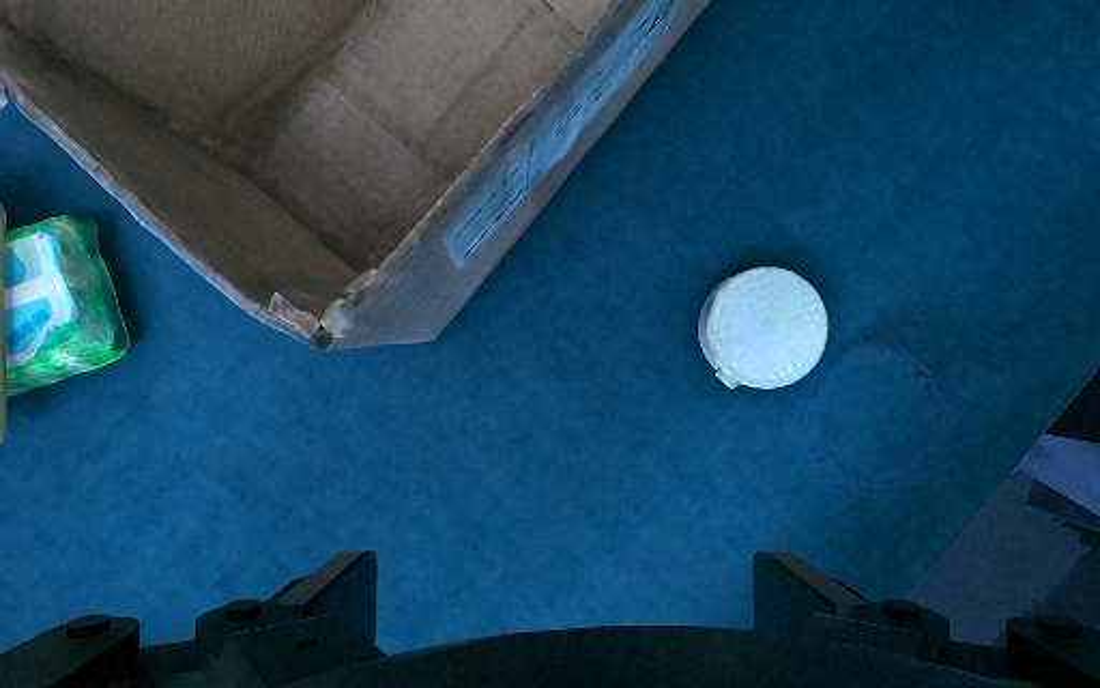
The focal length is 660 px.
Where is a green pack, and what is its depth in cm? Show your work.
Location: (63, 317)
Endpoints: (28, 225), (70, 376)
Size in the image = sqrt((70 - 28)**2 + (376 - 225)**2) = 157 px
True size ~ 7.1 cm
Distance from the camera = focal length * true size / size in the image = 660 * 7.1 / 157 = 29.8 cm
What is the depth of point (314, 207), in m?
0.320
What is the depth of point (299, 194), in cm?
32.0
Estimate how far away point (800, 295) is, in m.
0.305
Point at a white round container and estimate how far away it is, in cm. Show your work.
Location: (757, 342)
Endpoints: (707, 357), (820, 300)
Size in the image = sqrt((820 - 707)**2 + (357 - 300)**2) = 127 px
True size ~ 5.7 cm
Distance from the camera = focal length * true size / size in the image = 660 * 5.7 / 127 = 29.6 cm
